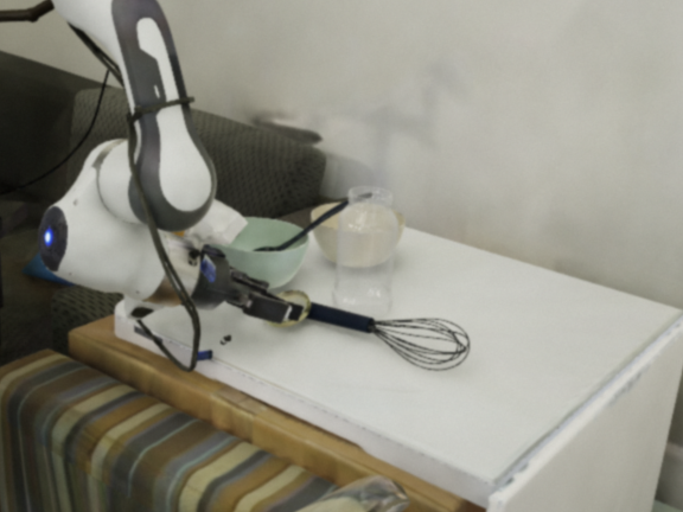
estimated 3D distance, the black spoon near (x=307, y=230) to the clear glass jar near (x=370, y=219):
16 centimetres
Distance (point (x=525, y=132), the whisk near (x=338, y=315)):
66 centimetres
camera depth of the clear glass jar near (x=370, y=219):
128 centimetres
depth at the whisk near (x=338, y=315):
127 centimetres
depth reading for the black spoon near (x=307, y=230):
142 centimetres
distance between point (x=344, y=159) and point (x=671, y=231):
70 centimetres
